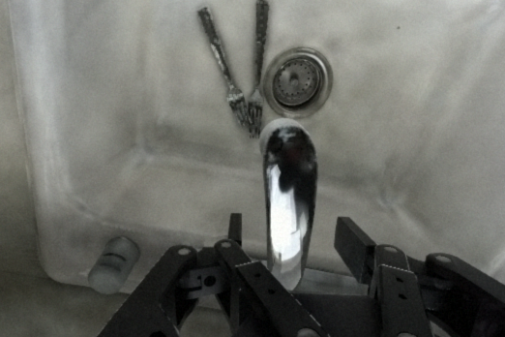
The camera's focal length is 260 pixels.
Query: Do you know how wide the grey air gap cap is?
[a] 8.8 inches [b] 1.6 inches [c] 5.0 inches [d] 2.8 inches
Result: b
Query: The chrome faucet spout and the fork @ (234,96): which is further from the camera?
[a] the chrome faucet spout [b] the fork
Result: b
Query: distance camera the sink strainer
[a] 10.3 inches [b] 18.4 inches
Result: b
